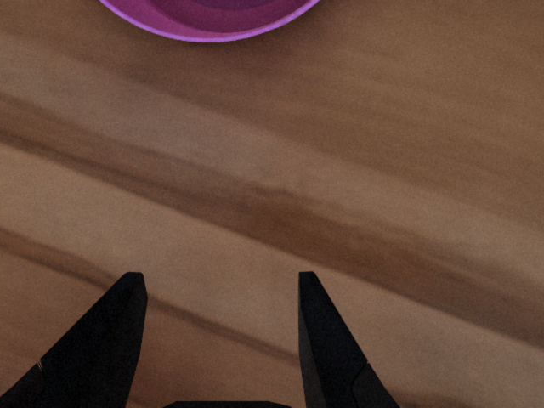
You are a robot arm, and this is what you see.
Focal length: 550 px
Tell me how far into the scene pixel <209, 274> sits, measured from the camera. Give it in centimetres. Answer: Approximately 24.5cm
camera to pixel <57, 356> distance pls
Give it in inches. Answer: Approximately 4.4in
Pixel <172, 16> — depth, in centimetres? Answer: Approximately 22.2cm
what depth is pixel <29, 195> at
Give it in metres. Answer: Approximately 0.252m
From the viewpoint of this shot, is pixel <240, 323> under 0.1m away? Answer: No
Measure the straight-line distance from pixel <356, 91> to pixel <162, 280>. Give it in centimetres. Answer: Approximately 11.9cm
